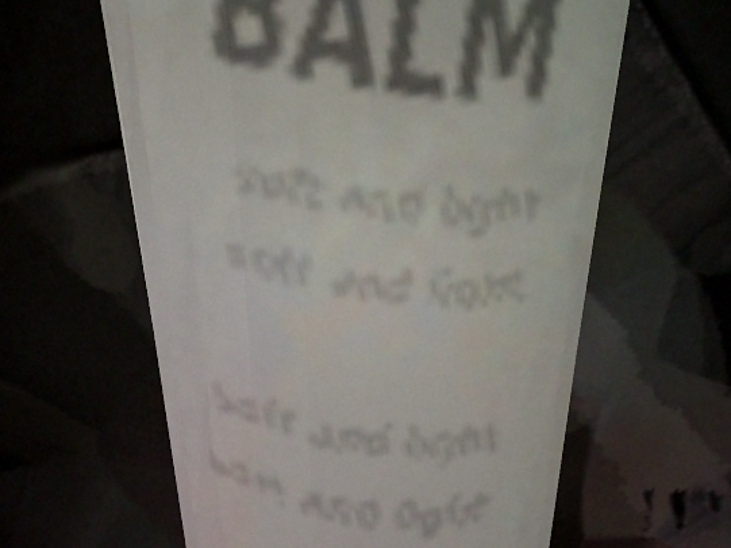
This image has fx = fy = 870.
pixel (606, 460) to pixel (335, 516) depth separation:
3.7 inches
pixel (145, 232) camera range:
2.7 inches
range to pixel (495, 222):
2.6 inches
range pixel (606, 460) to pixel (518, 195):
4.4 inches
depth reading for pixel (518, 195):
2.6 inches
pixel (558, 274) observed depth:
2.7 inches
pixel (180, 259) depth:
2.7 inches
